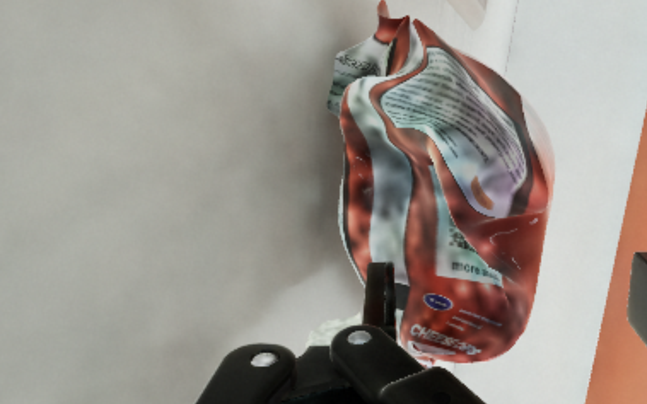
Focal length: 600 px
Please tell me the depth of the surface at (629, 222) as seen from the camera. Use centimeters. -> 42.5 centimeters.
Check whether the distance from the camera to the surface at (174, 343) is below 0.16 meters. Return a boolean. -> True
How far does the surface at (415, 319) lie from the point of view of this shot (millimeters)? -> 165 millimeters.
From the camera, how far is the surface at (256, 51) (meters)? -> 0.135 meters.
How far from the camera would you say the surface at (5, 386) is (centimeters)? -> 9.1 centimeters.
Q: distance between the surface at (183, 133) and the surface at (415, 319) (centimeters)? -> 8.3 centimeters.
